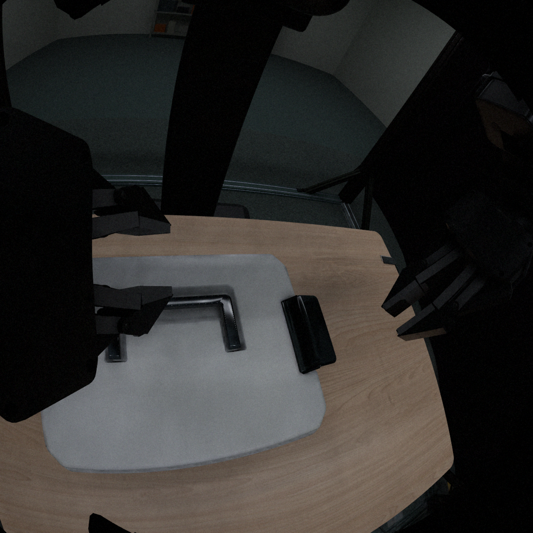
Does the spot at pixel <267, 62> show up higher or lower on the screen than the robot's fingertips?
higher
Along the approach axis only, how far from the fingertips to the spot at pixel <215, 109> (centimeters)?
approx. 26.0 cm
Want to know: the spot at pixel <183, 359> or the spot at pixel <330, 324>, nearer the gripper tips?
the spot at pixel <183, 359>
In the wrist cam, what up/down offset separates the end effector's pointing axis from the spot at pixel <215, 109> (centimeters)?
28.1 cm up
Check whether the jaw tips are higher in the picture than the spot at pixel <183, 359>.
yes
